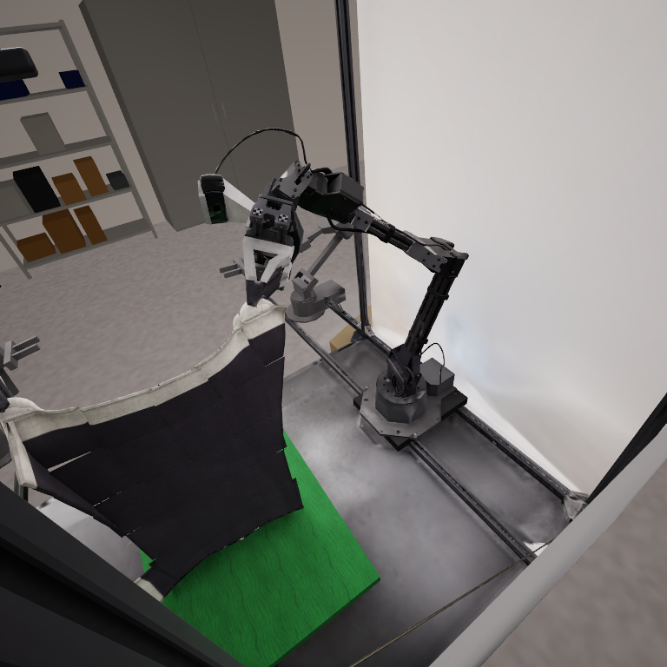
depth at the garment near (162, 447) (centimeters)	47.9
lens-to-spot at pixel (116, 465) distance (centimeters)	45.8
depth reading for the spot at pixel (366, 486) (centimeters)	85.5
the garment near (162, 447)–the spot at pixel (309, 549) distance (centimeters)	38.2
true distance the spot at pixel (366, 486) to the spot at pixel (266, 649) (centimeters)	35.3
the spot at pixel (266, 649) observed depth (centimeters)	59.2
